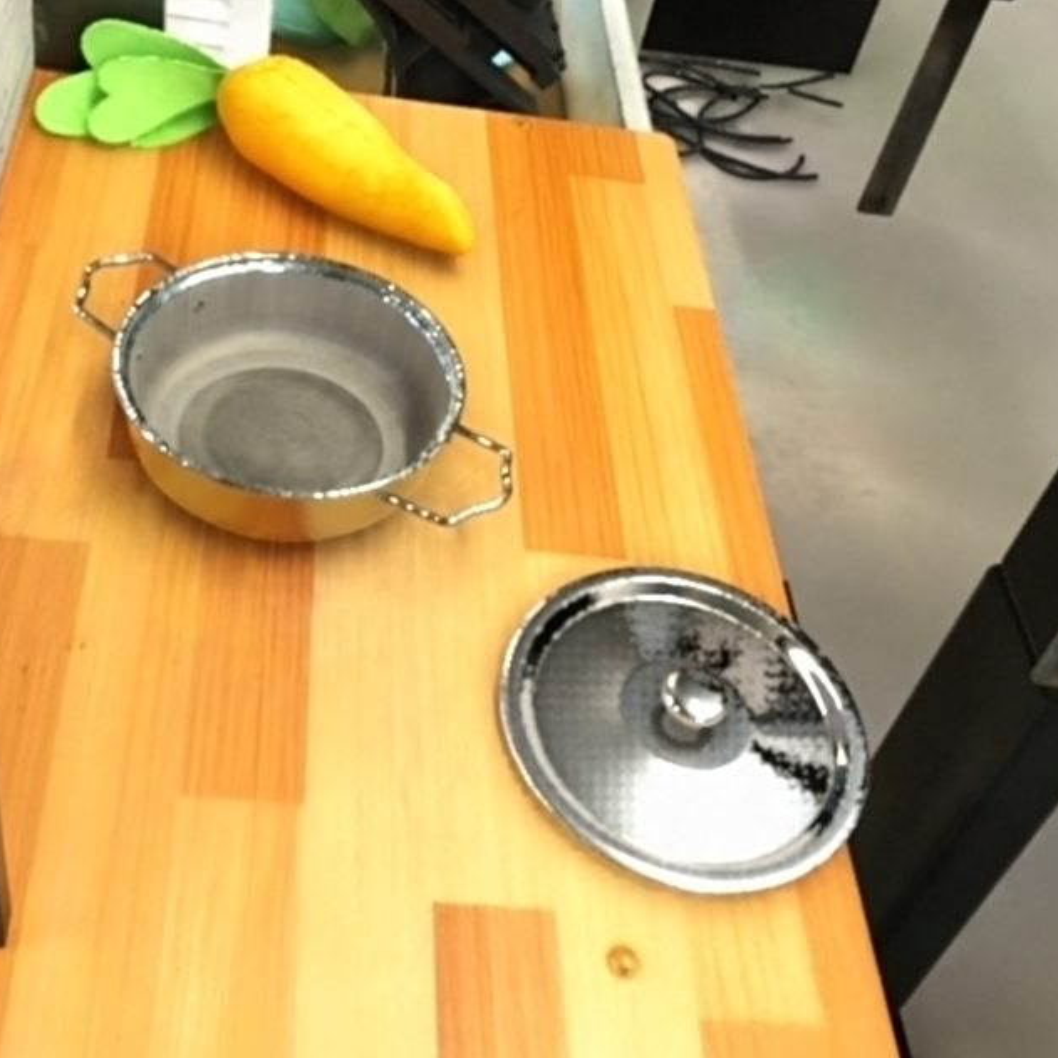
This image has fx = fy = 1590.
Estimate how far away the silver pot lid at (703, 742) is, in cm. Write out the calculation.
Real size ~ 9.8 cm
Endpoints: (522, 622), (846, 838)
Size in the image = sqrt((846 - 522)**2 + (838 - 622)**2) = 389 px
Distance = focal length * real size / size in the image = 1590 * 9.8 / 389 = 40.1 cm
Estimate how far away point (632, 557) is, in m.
0.46
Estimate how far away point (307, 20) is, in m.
0.80
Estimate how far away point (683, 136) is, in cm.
167.4
